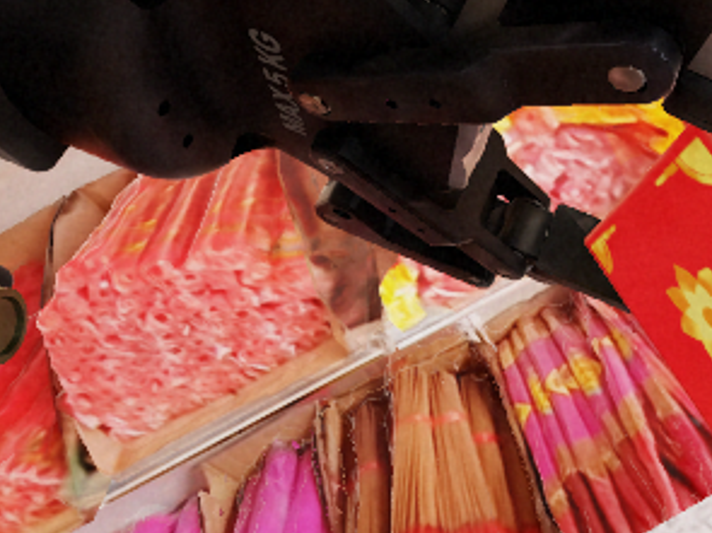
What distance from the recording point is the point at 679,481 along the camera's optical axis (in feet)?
1.996

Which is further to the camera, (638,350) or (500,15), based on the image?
(638,350)

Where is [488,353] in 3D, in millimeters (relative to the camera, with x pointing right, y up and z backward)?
(260, -162, -1003)

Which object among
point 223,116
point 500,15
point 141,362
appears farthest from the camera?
point 141,362

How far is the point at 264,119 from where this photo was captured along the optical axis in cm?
13.9

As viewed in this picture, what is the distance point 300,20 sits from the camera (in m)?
0.095

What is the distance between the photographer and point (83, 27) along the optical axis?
0.317 feet

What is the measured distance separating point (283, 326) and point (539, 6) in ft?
1.832

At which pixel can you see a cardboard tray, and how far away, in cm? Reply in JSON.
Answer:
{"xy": [95, 493], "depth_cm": 69.8}

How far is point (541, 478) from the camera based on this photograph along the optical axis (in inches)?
30.38

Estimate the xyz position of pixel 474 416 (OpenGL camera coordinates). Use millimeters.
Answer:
(215, -254, -928)

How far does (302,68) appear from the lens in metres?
0.100

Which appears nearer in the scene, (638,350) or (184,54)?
(184,54)

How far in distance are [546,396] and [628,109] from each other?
21.46 inches

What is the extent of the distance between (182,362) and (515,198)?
0.550 metres

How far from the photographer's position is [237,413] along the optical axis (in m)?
0.660

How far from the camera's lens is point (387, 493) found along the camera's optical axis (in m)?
0.909

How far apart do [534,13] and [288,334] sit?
0.564 meters
